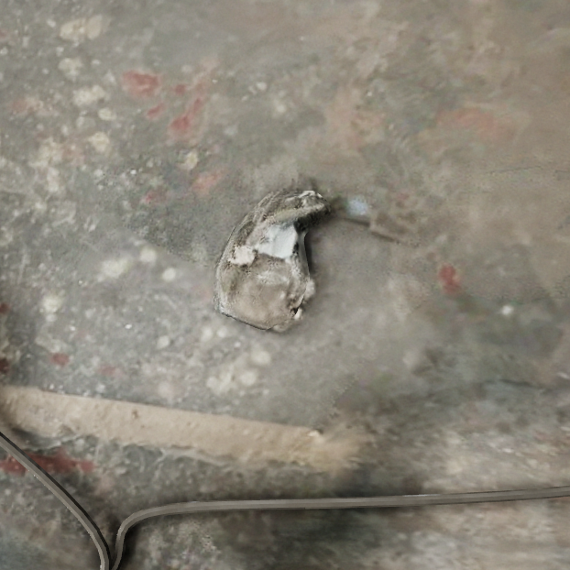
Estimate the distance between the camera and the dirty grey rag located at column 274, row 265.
Around 0.559 m
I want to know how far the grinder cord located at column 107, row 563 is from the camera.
Around 0.514 m
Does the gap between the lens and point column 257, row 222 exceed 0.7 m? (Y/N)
N
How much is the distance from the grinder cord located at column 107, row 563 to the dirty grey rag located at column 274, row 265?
Around 0.238 m
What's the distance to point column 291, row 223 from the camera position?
Around 0.563 m
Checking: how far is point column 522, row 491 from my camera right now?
Around 0.543 m
